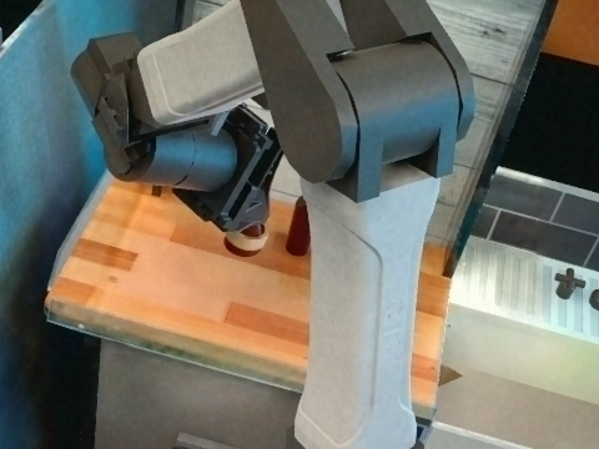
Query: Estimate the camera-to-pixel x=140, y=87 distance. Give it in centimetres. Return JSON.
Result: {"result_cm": 70.5}
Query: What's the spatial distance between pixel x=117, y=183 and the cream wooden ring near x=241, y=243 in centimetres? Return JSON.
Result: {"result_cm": 22.6}
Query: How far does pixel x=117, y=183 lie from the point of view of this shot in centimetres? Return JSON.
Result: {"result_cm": 112.2}
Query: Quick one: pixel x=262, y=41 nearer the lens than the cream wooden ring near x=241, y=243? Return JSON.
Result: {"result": true}
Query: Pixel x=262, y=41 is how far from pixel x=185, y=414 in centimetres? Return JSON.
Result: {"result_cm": 61.9}
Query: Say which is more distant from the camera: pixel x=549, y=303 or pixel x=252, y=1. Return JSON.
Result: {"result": "pixel x=549, y=303"}
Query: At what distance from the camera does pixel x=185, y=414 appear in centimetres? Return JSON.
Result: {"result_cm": 106.2}
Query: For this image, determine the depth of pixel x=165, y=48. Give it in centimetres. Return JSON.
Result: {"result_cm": 67.0}
